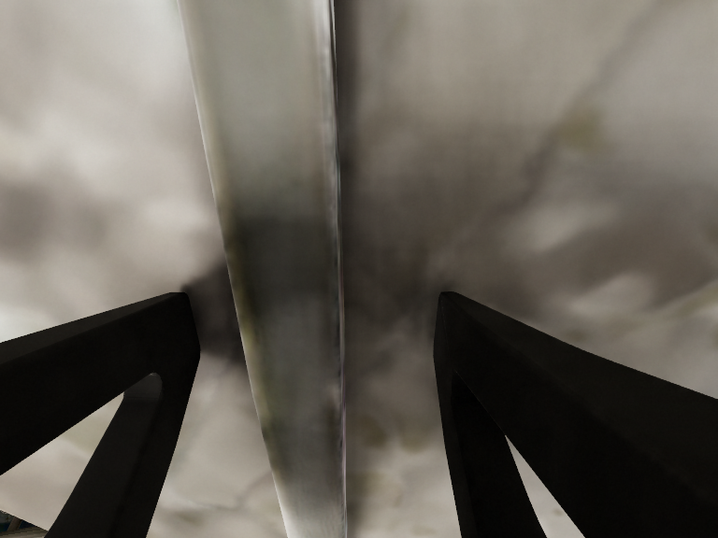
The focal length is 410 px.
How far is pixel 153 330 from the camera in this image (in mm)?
60

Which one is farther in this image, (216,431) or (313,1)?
(216,431)

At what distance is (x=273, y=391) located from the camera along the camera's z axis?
64mm

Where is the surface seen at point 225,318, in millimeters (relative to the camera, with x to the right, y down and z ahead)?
(-25, 9, 77)

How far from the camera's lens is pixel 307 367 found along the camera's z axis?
0.062m

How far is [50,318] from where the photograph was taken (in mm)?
77

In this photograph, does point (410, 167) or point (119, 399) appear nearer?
point (410, 167)

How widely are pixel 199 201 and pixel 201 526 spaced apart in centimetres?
9.1

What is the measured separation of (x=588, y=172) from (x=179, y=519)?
122mm

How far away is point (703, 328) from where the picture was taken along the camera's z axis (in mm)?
77

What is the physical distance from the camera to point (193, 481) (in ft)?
0.326

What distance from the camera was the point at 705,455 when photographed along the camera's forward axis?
0.022 metres

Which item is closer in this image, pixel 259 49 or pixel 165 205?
pixel 259 49

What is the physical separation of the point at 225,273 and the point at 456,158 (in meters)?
0.043

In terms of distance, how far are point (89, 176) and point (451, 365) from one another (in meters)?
0.063

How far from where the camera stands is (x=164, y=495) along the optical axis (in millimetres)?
102

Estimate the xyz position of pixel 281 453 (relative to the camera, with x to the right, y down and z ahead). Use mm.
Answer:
(-13, 32, 72)
